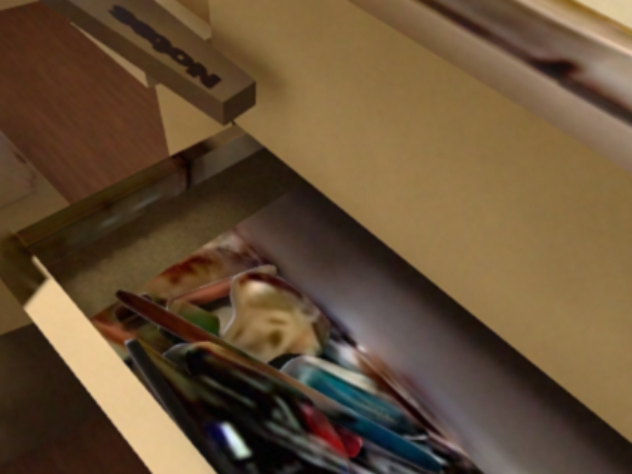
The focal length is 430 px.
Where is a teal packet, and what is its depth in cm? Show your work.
Location: (369, 400)
Opposite edges: (293, 358), (428, 431)
Apparent span = √((428 - 293)² + (431 - 358)²) = 153 px
True span ≈ 7.4 cm
Distance = focal length · true span / apparent span = 430 · 7.4 / 153 = 20.8 cm
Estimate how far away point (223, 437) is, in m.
0.180
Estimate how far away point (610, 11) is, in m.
0.119
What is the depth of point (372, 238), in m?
0.292
